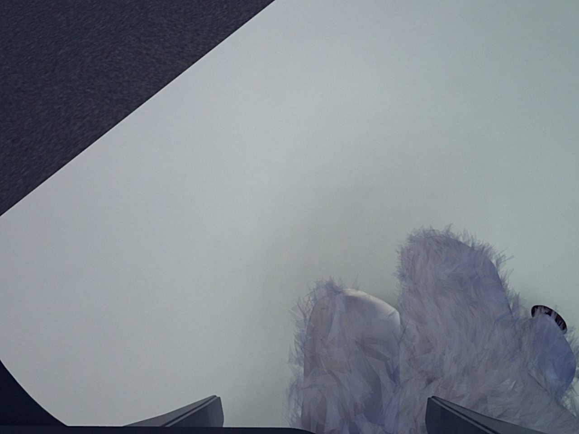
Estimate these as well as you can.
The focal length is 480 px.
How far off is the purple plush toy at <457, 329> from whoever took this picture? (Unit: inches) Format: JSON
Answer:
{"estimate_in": 8.4}
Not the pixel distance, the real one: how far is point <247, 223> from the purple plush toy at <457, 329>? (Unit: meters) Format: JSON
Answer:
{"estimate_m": 0.192}
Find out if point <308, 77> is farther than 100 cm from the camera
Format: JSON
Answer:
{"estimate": false}
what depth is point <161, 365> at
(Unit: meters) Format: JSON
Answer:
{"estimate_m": 0.311}
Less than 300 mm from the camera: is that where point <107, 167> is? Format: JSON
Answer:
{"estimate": false}
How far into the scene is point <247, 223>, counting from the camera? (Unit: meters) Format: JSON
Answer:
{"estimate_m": 0.368}
